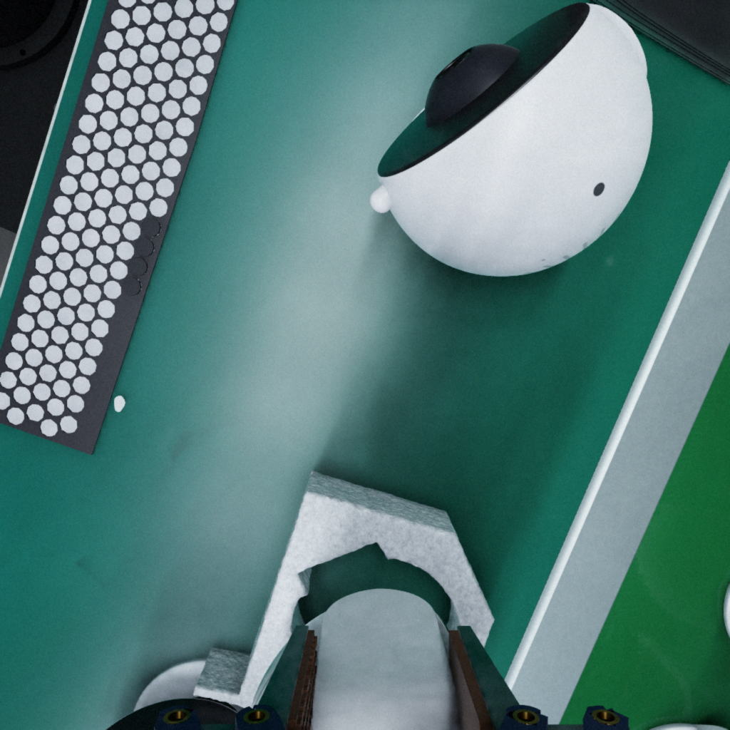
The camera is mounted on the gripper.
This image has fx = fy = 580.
Compute the depth of the surface at (693, 486) in camera coordinates. I need it in inches. Answer in JSON. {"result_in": 13.4}
I want to know how far the hexagonal block ring at pixel (367, 513) is from the surface at (73, 339). I need it in inches. Answer in JSON. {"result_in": 7.3}
Depth of the hexagonal block ring at pixel (367, 513) from the viewer in inches? Answer in JSON. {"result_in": 11.7}
If I'm looking through this camera, how far away is the surface at (73, 339) in inches? Answer in JSON. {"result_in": 12.6}
depth from camera for the surface at (323, 43)
I need it in inches. Answer in JSON. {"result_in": 12.1}
The surface at (22, 604) is how far from the surface at (679, 219) in inches? Answer in JSON. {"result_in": 17.0}
